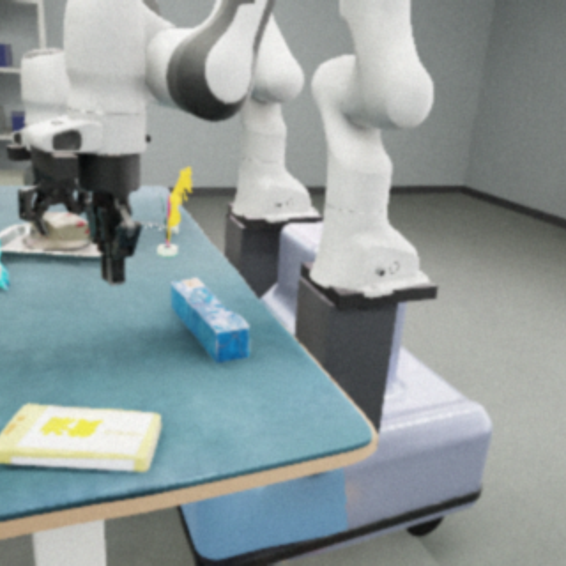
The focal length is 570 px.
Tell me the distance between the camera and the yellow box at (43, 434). 56.7 centimetres
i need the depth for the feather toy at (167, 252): 114.9 centimetres
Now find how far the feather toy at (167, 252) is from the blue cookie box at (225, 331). 45.5 centimetres
